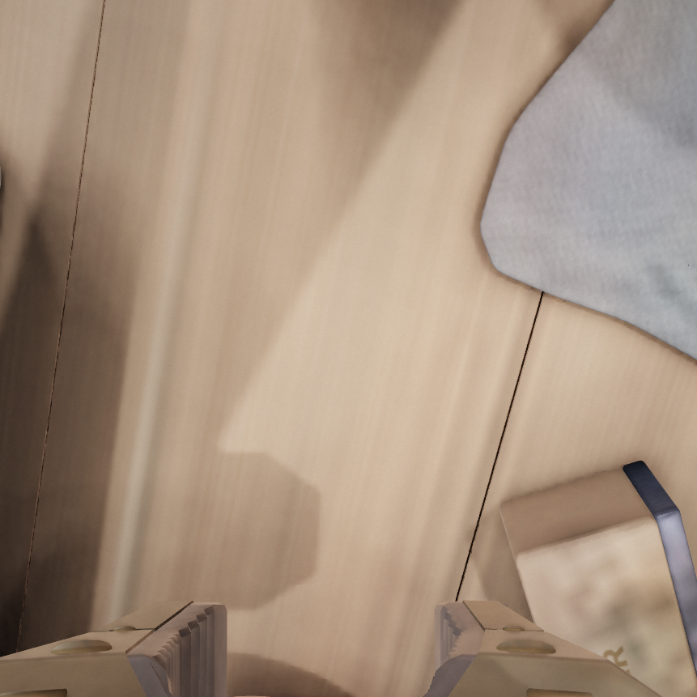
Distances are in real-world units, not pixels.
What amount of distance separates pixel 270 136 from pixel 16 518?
0.509ft

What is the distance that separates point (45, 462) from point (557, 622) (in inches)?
6.83

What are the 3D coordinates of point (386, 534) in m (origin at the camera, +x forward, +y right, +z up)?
(0.316, 0.013, -0.064)

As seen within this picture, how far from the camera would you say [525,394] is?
0.990 feet

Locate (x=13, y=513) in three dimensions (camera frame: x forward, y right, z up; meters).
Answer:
(0.317, -0.114, -0.056)

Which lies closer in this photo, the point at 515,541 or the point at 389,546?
the point at 515,541

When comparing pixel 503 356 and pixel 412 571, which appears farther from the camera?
pixel 412 571

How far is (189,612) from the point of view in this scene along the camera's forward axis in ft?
0.51

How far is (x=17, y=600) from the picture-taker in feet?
1.07

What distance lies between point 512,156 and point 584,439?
0.318 feet

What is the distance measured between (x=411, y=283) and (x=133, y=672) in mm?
204

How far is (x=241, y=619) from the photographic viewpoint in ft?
1.07

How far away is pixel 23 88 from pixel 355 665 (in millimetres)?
220

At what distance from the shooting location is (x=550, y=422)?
30.4cm

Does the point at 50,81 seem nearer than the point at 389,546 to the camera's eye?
Yes

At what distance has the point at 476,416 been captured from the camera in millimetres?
304

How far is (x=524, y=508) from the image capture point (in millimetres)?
299

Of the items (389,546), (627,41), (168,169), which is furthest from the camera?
(389,546)

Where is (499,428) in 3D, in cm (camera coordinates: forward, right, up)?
(30.5, 5.0, -2.6)

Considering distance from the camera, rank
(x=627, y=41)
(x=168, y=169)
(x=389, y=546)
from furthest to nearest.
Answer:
(x=389, y=546), (x=168, y=169), (x=627, y=41)

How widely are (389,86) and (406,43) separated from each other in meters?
0.01

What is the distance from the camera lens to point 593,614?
27.8 centimetres

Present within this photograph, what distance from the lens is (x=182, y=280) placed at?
294 mm
